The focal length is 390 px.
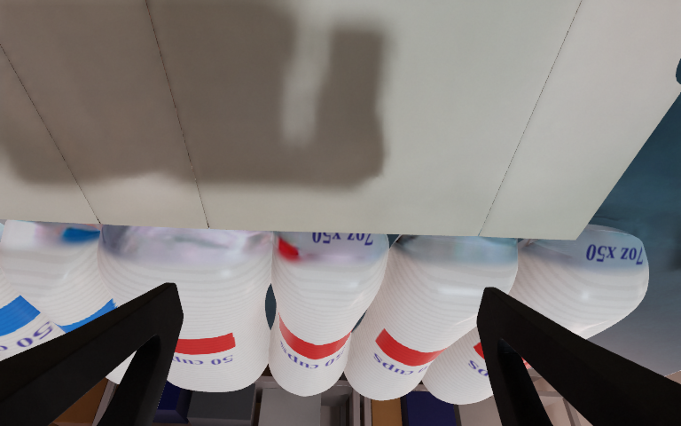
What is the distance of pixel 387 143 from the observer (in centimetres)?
15.6

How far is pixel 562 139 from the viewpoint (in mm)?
154

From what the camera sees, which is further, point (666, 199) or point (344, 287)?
point (666, 199)

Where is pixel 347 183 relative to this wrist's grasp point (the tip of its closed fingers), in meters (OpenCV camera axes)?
(0.006, -0.039, 0.056)

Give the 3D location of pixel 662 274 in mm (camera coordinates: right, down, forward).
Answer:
(292, 56, 349)

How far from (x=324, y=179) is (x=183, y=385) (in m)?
0.340

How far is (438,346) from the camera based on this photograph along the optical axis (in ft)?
1.012

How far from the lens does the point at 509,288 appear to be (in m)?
0.257

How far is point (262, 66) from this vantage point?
5.26 inches

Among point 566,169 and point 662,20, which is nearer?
point 662,20

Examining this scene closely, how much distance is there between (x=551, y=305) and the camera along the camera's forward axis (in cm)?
26.7

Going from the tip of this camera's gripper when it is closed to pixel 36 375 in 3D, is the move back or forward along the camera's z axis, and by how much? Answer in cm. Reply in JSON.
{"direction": "back", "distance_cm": 5.2}

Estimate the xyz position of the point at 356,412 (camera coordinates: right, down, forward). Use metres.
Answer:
(0.072, 0.875, 1.695)

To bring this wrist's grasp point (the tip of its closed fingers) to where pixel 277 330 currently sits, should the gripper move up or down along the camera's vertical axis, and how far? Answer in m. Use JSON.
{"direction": "down", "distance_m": 0.087}

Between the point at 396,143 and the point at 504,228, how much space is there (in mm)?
77

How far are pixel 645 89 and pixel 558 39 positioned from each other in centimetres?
4.2

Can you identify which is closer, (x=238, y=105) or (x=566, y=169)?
(x=238, y=105)

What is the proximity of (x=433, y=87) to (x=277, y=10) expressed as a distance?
5.9cm

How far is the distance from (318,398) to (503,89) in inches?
75.19

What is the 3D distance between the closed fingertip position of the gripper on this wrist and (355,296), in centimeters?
14.1

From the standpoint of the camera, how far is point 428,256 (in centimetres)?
25.4

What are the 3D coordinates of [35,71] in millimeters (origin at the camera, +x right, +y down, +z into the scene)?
(-106, -49, 135)

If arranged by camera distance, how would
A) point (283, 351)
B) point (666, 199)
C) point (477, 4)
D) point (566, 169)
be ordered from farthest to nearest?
point (283, 351)
point (666, 199)
point (566, 169)
point (477, 4)

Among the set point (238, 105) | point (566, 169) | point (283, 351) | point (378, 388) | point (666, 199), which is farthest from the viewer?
point (378, 388)

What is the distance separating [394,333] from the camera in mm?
314

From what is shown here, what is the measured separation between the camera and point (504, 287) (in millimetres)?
255

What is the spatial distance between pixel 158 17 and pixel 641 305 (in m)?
0.487
